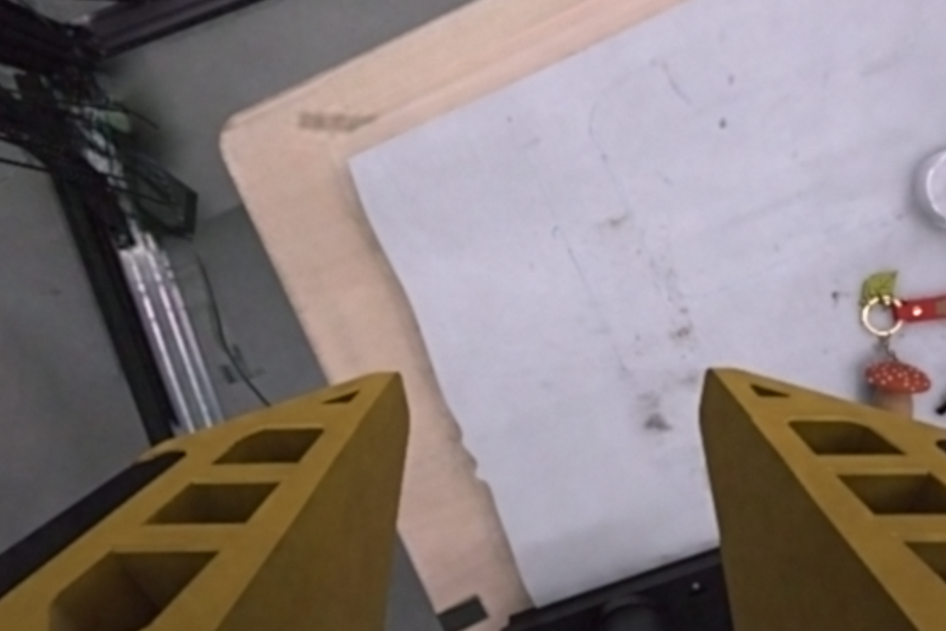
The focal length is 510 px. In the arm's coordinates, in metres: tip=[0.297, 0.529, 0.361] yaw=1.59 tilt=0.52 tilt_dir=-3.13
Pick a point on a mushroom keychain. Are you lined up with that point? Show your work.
Mushroom keychain: at (892, 380)
Spot straight below the gripper: (548, 278)
Error right in the image: about 0.238 m
Error up in the image: about -0.073 m
Image right, in the arm's axes = (cos(yaw), sin(yaw)) = (cos(1.59), sin(1.59)) = (-0.019, 1.000)
Image up, in the arm's axes = (-sin(yaw), cos(yaw)) = (-1.000, -0.019)
Move = error right * image right + error up * image up = 0.238 * (-0.019, 1.000) + (-0.073) * (-1.000, -0.019) = (0.068, 0.239) m
Goal = tip + move = (0.297, 0.529) + (0.068, 0.239) = (0.365, 0.768) m
Distance to move = sqrt(0.068^2 + 0.239^2) = 0.248 m
Lined up (within 0.02 m)? 0.248 >= 0.02, so no
